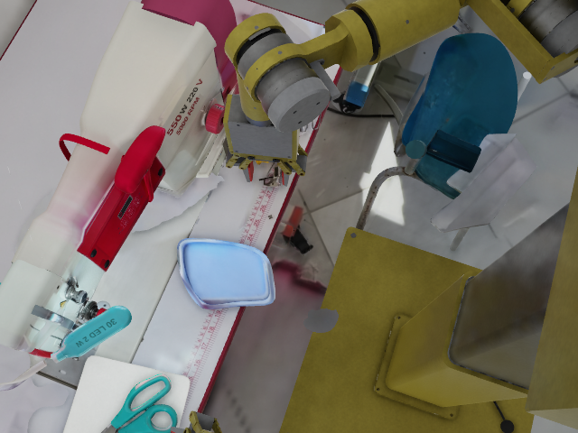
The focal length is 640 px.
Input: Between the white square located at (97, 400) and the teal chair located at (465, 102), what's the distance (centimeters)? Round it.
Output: 100 centimetres
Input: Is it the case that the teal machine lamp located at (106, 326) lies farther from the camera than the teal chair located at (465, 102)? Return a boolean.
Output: false
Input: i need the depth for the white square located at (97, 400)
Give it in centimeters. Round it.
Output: 90 centimetres
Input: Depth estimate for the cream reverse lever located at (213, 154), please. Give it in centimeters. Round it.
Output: 95 centimetres
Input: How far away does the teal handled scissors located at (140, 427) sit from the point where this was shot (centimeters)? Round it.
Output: 88 centimetres
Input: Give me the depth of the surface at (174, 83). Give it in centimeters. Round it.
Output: 80 centimetres
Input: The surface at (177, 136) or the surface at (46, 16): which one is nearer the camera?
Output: the surface at (177, 136)
